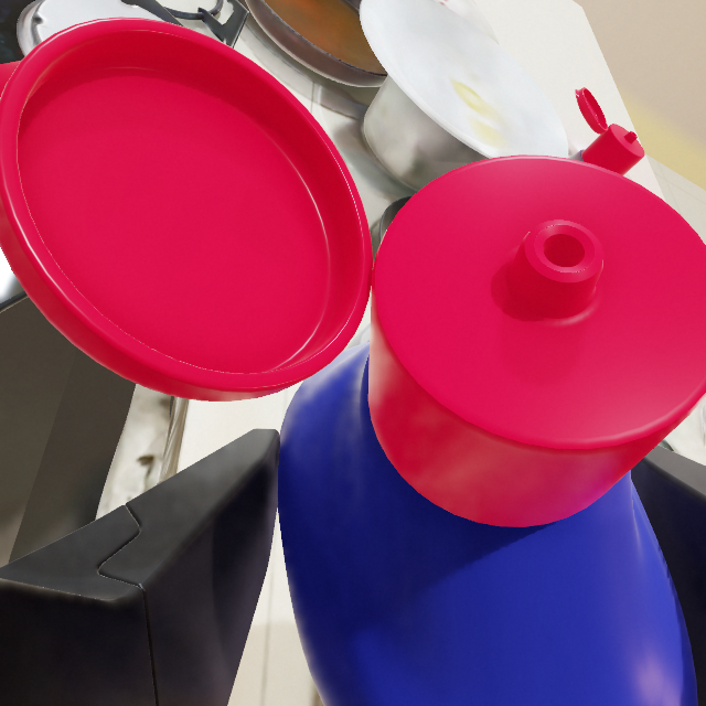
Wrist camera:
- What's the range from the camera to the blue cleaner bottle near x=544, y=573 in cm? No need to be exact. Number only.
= 6
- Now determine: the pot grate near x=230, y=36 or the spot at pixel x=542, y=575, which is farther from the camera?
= pot grate near x=230, y=36
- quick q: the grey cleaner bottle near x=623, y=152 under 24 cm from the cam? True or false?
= False
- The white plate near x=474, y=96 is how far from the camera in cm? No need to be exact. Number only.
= 67
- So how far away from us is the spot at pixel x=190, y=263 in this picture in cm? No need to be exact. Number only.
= 5
